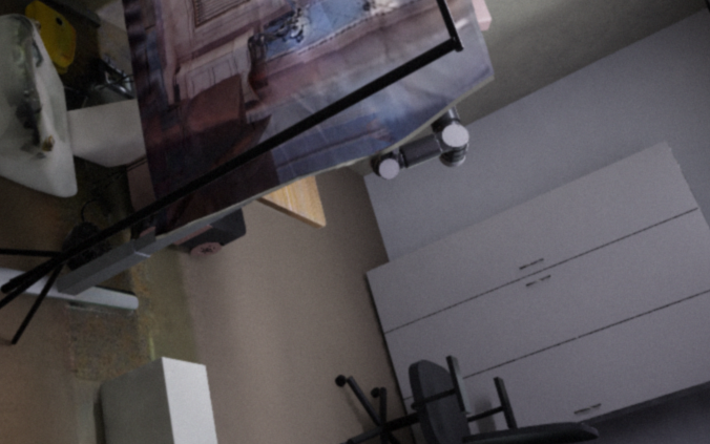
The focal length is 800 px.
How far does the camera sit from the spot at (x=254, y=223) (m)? 4.1
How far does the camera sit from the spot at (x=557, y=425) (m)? 3.5
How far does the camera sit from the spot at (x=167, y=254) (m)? 3.3
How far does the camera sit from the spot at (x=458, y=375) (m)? 3.7
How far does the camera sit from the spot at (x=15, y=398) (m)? 2.4
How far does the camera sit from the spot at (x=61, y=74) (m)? 3.2
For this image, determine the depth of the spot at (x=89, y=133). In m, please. 3.1
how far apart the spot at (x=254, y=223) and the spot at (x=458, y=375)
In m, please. 1.3
